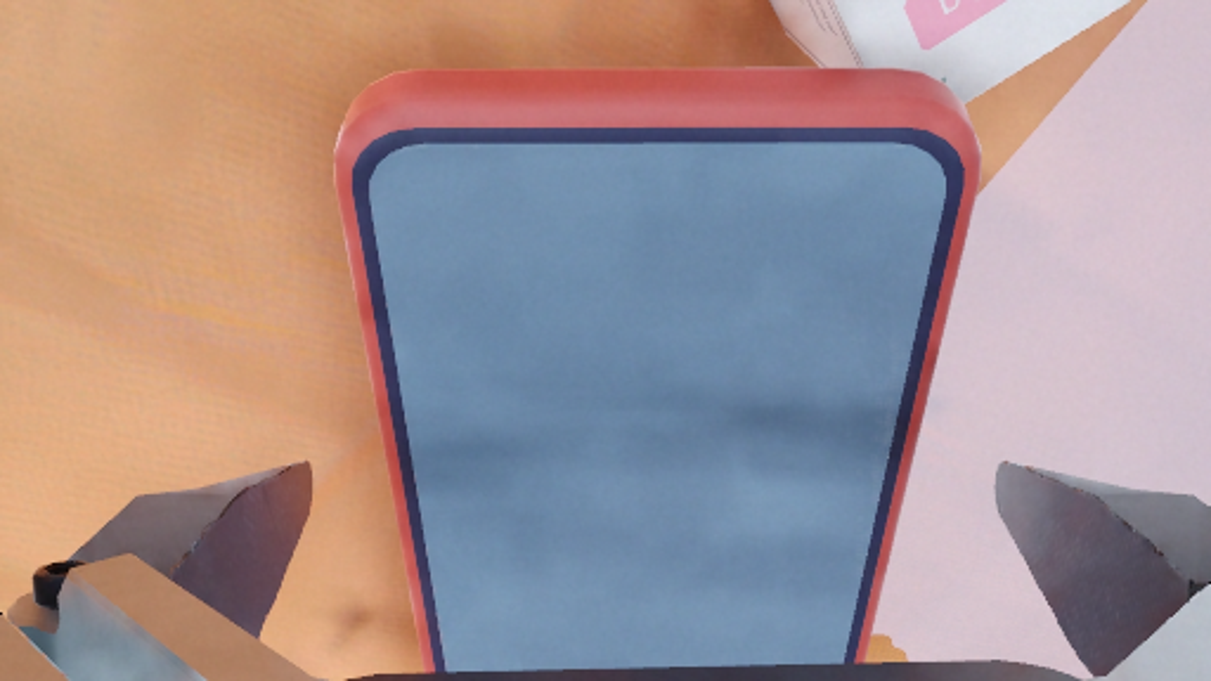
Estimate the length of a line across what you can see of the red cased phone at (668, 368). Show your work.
Real size ≈ 7.6 cm
Edges: (369, 370), (936, 367)
Size in the image = √((936 − 369)² + (370 − 367)²) = 567 px
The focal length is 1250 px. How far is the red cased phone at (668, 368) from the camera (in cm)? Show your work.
Depth = focal length × real size / size in the image = 1250 × 7.6 / 567 = 16.8 cm
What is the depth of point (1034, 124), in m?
0.21
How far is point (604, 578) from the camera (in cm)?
19.9
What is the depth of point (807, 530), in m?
0.19
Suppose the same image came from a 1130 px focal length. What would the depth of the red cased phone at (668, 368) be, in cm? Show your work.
Depth = focal length × real size / size in the image = 1130 × 7.6 / 567 = 15.1 cm
